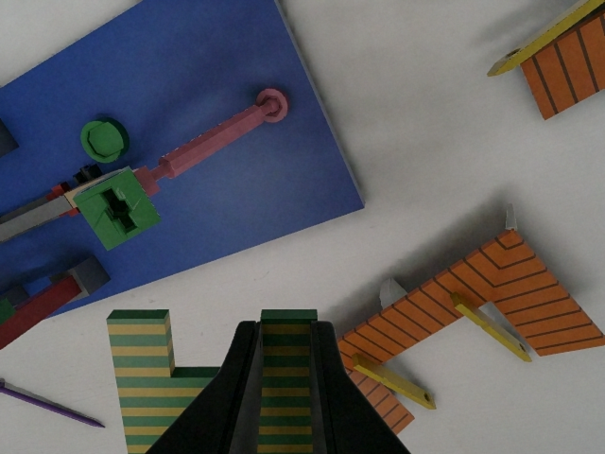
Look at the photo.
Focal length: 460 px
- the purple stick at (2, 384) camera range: 19.8 inches.
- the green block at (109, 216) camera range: 7.1 inches.
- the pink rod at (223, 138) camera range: 10.4 inches.
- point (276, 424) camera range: 6.2 inches.
